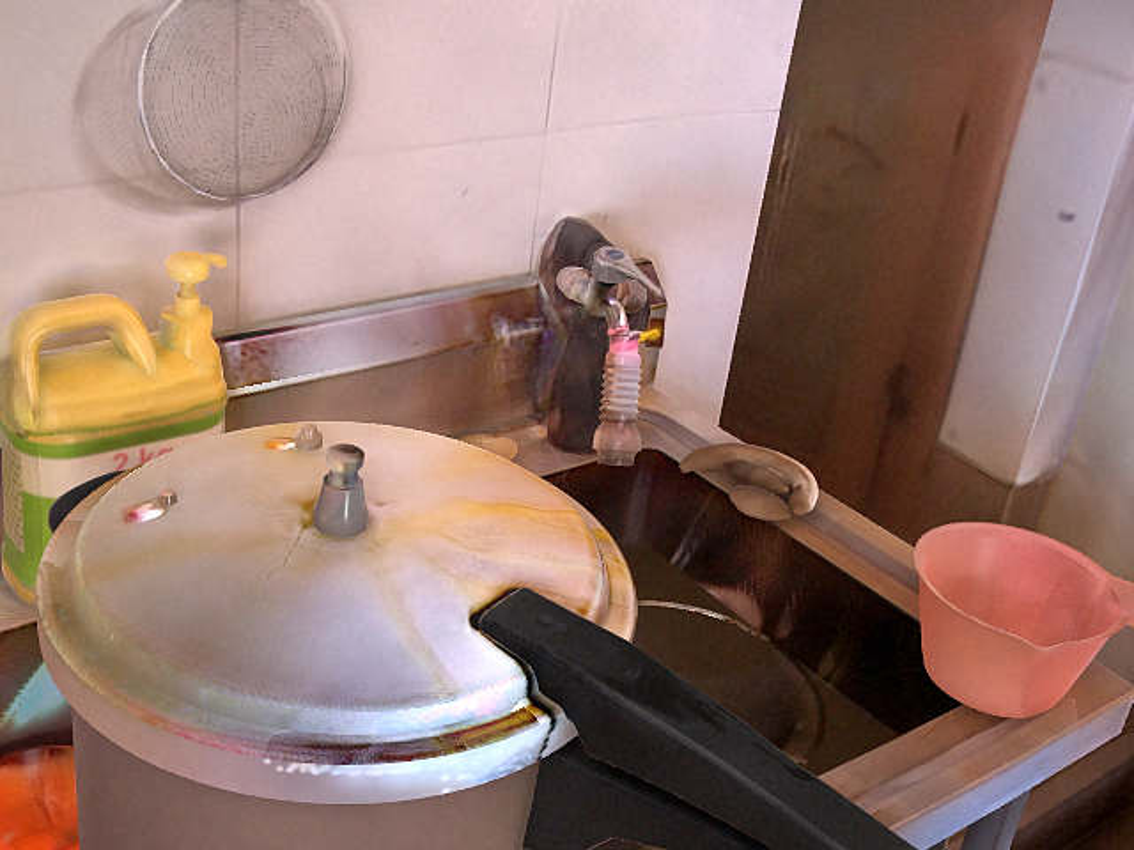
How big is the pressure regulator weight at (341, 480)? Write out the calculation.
Real size ≈ 4.7 cm
Endpoints: (341, 444), (341, 536)
Size in the image = 536 − 444 = 92 px
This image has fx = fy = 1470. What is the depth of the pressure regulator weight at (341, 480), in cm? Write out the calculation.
Distance = focal length × real size ÷ size in the image = 1470 × 4.7 ÷ 92 = 75.1 cm
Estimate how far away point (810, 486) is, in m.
1.291
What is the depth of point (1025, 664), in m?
1.026
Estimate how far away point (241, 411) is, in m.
1.177
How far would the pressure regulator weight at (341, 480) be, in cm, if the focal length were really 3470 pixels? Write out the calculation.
Distance = focal length × real size ÷ size in the image = 3470 × 4.7 ÷ 92 = 177.3 cm
